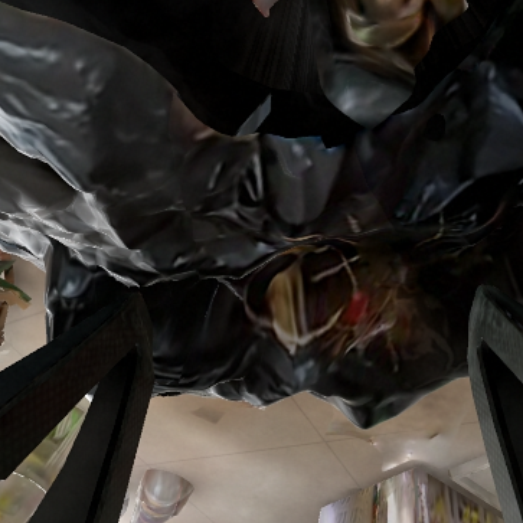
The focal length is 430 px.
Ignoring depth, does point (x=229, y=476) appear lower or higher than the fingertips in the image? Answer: Lower.
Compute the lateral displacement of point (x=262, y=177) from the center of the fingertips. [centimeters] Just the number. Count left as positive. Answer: 2.7
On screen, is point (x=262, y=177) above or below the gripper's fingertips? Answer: Above.
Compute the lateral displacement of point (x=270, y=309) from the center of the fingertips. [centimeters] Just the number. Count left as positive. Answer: 3.2
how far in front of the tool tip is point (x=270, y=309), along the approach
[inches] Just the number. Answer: 6.2
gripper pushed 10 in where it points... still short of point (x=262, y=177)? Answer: No.
